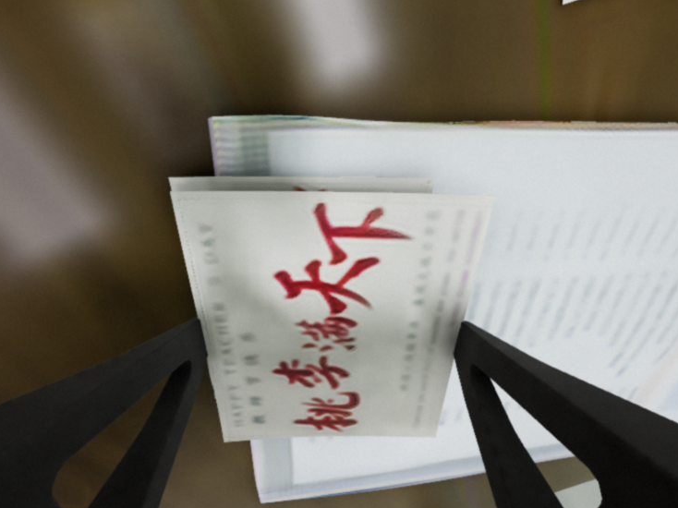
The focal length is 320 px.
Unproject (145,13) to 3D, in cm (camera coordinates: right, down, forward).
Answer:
(-5.4, -6.8, 8.9)

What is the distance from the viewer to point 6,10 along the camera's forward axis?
8.4 cm

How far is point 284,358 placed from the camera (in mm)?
119

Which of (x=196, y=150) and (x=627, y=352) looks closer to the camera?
(x=196, y=150)

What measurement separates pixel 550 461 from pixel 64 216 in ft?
1.094

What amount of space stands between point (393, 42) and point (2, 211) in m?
0.141

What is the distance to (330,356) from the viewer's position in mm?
119

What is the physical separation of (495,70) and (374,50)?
43 mm

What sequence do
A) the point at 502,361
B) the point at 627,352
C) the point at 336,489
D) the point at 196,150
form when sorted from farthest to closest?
the point at 336,489 > the point at 627,352 > the point at 196,150 > the point at 502,361

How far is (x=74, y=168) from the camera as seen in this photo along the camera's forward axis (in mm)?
105

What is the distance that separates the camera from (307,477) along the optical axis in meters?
0.201

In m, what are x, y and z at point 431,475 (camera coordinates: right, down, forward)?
(0.061, 0.146, 0.216)

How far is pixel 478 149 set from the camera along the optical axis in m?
0.118

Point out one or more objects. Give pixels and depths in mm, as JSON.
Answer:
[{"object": "white greeting card", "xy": [365, 287], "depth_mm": 105}]

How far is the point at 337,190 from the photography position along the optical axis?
11.4 centimetres

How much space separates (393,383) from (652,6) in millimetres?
158

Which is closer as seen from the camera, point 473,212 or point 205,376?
point 473,212

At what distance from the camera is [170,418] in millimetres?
93
